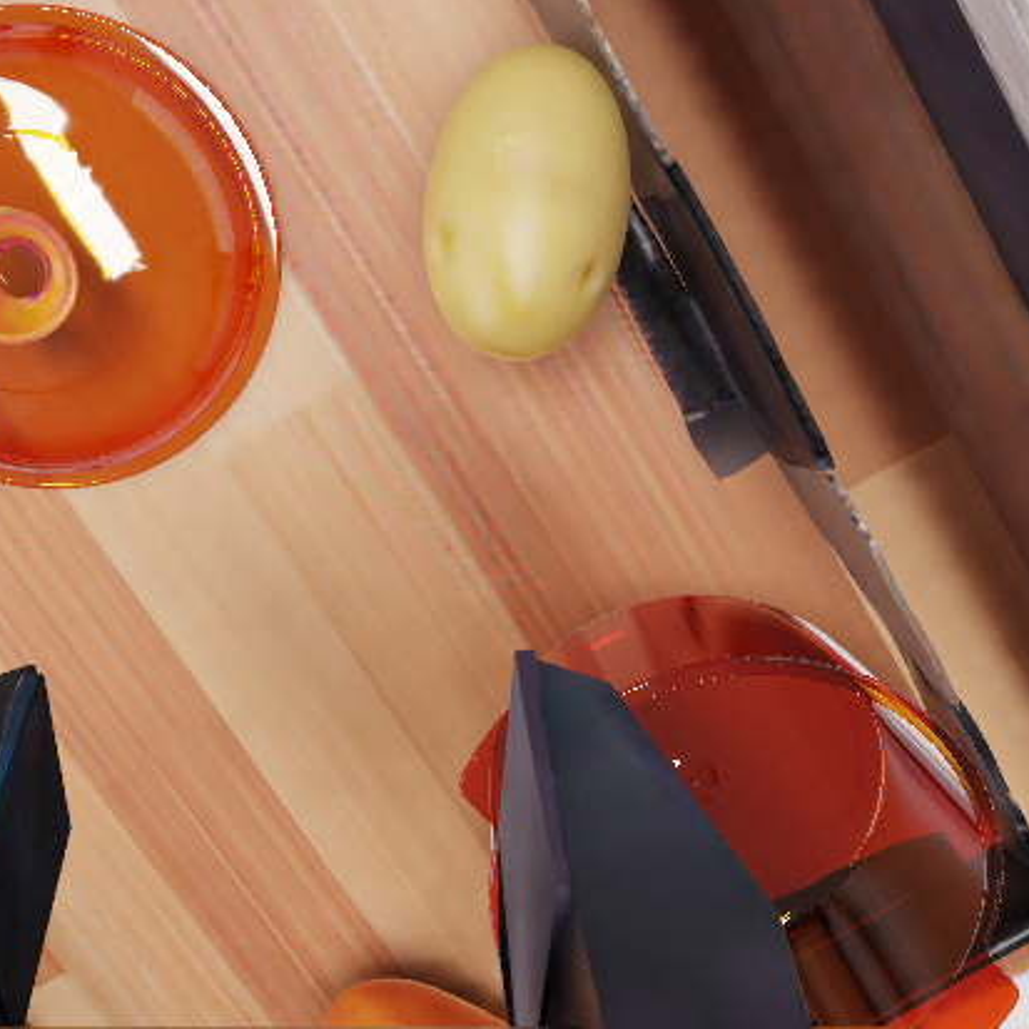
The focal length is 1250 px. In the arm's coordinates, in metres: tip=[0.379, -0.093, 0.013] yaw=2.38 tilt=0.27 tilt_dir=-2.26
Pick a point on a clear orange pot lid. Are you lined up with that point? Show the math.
Clear orange pot lid: pixel (90, 310)
Spot straight below the gripper: (315, 466)
Gap right in the picture ≈ -0.037 m
Gap up in the picture ≈ 0.032 m
Picture right, in the arm's axes = (cos(yaw), sin(yaw)) = (cos(2.38), sin(2.38)) = (-0.724, 0.690)
Picture up, in the arm's axes = (-sin(yaw), cos(yaw)) = (-0.690, -0.724)
Move = gap right · picture right + gap up · picture up = -0.037 · (-0.724, 0.690) + 0.032 · (-0.690, -0.724) = (0.005, -0.049) m
New position = tip + move = (0.379, -0.093) + (0.005, -0.049) = (0.384, -0.142) m
Distance to move = √(0.005² + (-0.049)²) = 0.049 m
Lined up (within 0.02 m)? 0.049 ≥ 0.02, so no
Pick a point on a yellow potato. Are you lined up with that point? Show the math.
Yellow potato: pixel (551, 180)
Spot straight below the gripper: (315, 466)
Gap right in the picture ≈ 0.037 m
Gap up in the picture ≈ 0.054 m
Picture right, in the arm's axes = (cos(yaw), sin(yaw)) = (cos(2.38), sin(2.38)) = (-0.724, 0.690)
Picture up, in the arm's axes = (-sin(yaw), cos(yaw)) = (-0.690, -0.724)
Move = gap right · picture right + gap up · picture up = 0.037 · (-0.724, 0.690) + 0.054 · (-0.690, -0.724) = (-0.064, -0.014) m
New position = tip + move = (0.379, -0.093) + (-0.064, -0.014) = (0.315, -0.107) m
Distance to move = √((-0.064)² + (-0.014)²) = 0.066 m
Lined up (within 0.02 m)? 0.066 ≥ 0.02, so no
